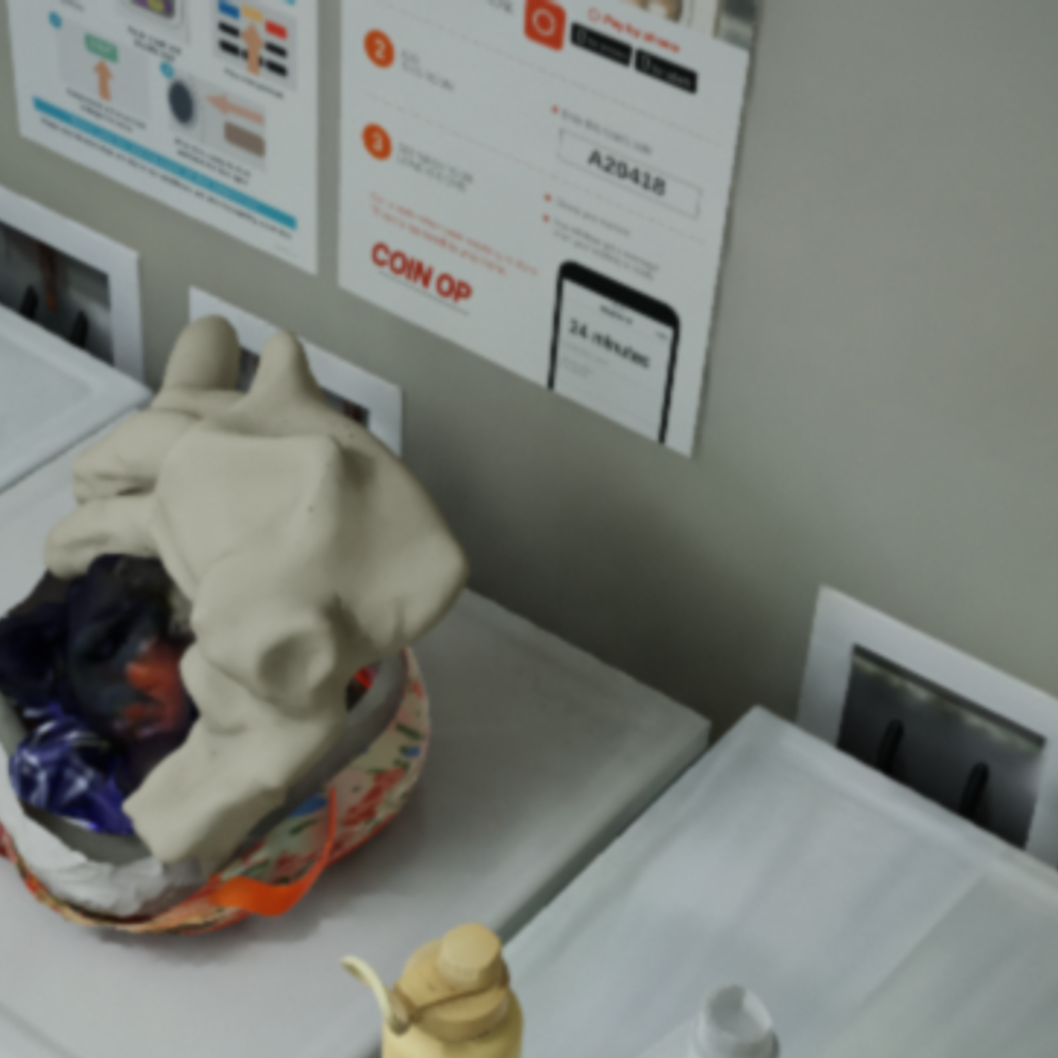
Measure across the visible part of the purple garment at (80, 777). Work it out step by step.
True span ≈ 6.8 cm
Edges: (62, 818), (99, 737)
Span in pixels = √((99 − 62)² + (818 − 737)²) = 89 px
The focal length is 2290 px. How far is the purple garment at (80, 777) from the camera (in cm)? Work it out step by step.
Distance from the camera = focal length × true span / span in pixels = 2290 × 6.8 / 89 = 175.0 cm
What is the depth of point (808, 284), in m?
1.89
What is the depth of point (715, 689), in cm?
222.4
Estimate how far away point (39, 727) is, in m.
1.75
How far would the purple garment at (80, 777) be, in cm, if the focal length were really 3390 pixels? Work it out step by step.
Distance from the camera = focal length × true span / span in pixels = 3390 × 6.8 / 89 = 259.0 cm
